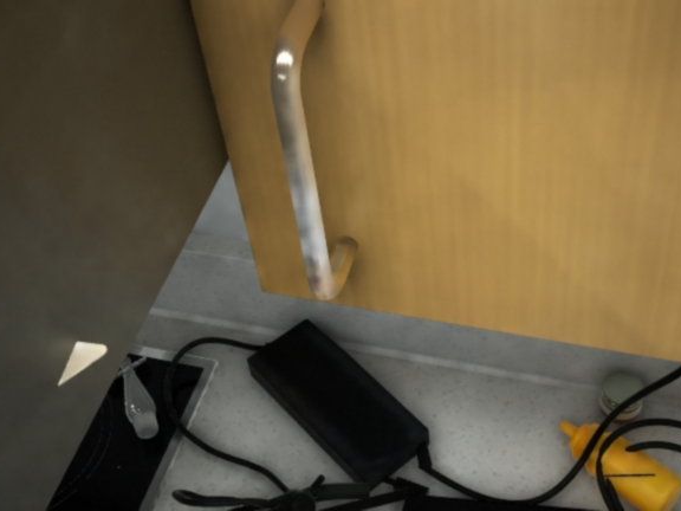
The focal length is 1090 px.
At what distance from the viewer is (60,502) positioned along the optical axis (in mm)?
938

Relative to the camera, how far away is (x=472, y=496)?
0.895 metres

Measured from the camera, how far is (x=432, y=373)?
991 millimetres

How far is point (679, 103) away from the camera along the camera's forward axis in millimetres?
297

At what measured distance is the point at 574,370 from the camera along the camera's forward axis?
3.125ft

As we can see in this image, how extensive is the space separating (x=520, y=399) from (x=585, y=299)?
60.9 centimetres

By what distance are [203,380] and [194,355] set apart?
35 millimetres

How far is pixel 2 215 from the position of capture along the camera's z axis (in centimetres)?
25.0

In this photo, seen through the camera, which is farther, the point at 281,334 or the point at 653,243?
the point at 281,334

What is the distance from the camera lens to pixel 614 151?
317 millimetres

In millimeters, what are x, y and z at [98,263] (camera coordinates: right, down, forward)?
(-65, 2, 296)

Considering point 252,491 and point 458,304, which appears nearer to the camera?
point 458,304

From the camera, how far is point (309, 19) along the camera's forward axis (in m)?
0.299

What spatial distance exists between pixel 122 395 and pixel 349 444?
226mm

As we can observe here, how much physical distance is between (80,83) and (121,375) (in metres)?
0.776

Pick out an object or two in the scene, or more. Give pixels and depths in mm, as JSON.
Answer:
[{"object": "black cable", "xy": [194, 440], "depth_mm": 957}, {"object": "yellow mustard bottle", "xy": [665, 480], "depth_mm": 850}]

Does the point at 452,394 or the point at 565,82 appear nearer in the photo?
the point at 565,82

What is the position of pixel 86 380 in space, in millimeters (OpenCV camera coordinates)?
(-69, 34, 300)
